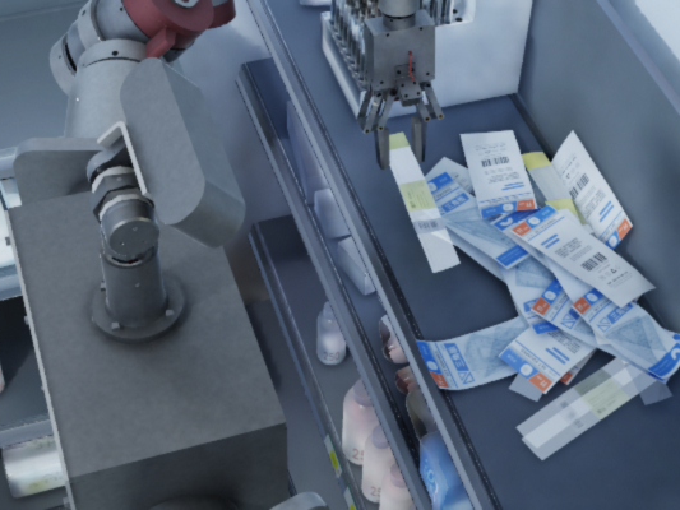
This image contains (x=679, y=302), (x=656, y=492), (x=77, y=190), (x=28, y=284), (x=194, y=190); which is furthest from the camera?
(x=679, y=302)

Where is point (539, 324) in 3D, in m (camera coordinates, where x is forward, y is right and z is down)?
(1.680, 0.248, 0.087)

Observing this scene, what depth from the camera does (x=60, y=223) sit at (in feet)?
3.599

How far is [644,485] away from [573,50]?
1.954 feet

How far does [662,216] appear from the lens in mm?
1659

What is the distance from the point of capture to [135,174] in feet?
2.999

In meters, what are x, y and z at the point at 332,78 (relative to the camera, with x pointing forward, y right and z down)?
(2.022, -0.011, -0.265)

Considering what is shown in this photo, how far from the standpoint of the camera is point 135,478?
961mm

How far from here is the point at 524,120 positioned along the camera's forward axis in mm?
1975

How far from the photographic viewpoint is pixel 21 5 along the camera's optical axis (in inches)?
82.87

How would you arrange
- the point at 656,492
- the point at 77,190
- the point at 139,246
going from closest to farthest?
1. the point at 139,246
2. the point at 77,190
3. the point at 656,492

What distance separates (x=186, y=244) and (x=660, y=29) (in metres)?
0.885

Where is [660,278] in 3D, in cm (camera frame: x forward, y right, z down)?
(170.5, 40.5, 3.0)

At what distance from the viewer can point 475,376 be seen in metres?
1.647

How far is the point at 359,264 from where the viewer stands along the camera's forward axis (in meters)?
2.000

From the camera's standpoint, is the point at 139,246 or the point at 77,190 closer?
the point at 139,246

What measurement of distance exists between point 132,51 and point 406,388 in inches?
29.25

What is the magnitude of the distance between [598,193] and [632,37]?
23.3cm

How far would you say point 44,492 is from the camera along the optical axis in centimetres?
250.9

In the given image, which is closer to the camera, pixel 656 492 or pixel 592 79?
pixel 656 492

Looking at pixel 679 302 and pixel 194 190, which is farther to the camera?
pixel 679 302

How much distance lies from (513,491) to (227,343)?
63.1 centimetres

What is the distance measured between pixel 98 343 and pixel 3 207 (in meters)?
1.214
